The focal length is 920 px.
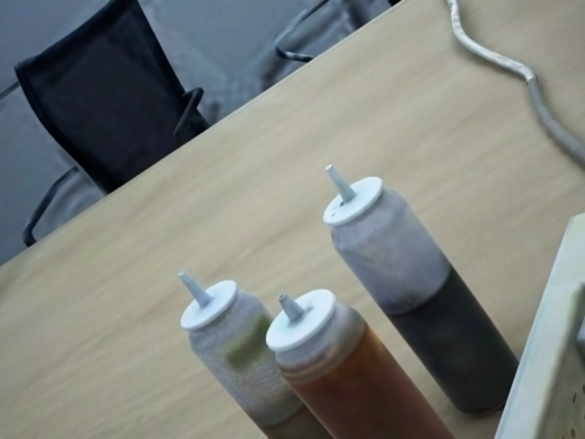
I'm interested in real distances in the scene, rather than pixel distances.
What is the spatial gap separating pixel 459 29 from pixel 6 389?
2.282 feet

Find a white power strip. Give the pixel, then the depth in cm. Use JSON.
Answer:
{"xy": [556, 393], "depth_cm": 45.8}

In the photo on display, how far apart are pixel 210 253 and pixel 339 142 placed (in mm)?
202

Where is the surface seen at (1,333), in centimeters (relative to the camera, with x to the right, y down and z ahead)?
(-42.5, 16.7, 133.8)

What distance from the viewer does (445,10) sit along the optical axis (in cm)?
126.0

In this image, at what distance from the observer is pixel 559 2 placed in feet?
3.343

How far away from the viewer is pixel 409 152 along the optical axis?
93.9 centimetres

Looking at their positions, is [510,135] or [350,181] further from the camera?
[350,181]

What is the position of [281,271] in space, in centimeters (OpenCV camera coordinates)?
(-1.0, 5.1, 89.9)

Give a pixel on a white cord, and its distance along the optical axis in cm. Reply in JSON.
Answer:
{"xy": [474, 46], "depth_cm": 101.9}

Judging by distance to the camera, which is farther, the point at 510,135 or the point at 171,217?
the point at 171,217

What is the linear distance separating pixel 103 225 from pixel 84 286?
226 millimetres

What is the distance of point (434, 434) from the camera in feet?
1.468

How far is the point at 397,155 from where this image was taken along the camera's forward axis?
953 millimetres

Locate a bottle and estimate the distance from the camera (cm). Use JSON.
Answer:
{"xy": [408, 273], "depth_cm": 50.8}

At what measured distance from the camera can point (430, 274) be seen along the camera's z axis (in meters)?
0.512

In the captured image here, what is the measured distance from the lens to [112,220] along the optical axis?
57.89 inches

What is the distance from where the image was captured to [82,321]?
1153 mm

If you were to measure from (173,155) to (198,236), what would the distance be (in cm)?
45.0

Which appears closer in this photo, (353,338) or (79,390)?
(353,338)
